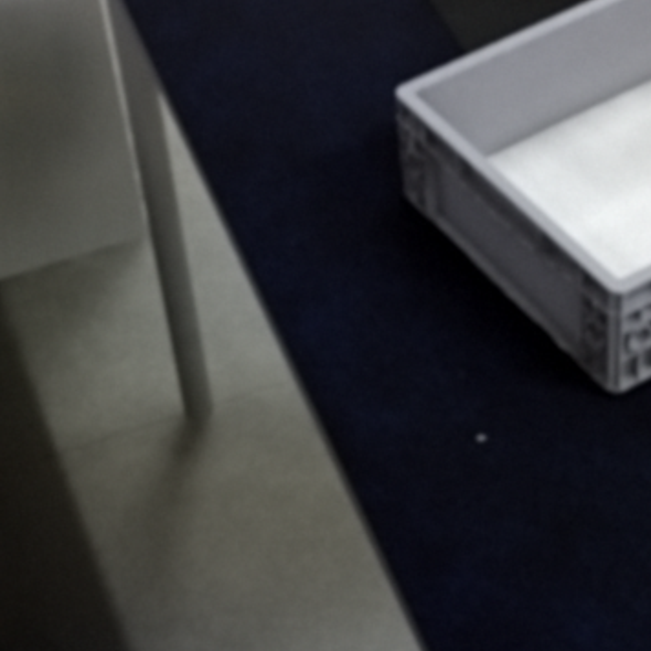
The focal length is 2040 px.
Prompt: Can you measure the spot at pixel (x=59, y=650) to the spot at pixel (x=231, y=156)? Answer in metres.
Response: approximately 0.8 metres

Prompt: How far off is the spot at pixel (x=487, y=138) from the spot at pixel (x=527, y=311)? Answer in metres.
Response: approximately 0.2 metres

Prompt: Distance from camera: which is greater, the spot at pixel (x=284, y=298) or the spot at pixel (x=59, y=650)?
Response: the spot at pixel (x=59, y=650)

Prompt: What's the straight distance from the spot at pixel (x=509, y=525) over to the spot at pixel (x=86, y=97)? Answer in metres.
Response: approximately 1.4 metres

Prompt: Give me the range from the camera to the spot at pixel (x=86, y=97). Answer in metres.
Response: approximately 2.7 metres

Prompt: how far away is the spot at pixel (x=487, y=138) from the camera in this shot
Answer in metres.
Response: approximately 1.7 metres

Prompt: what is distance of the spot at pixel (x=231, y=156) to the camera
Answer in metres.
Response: approximately 1.8 metres

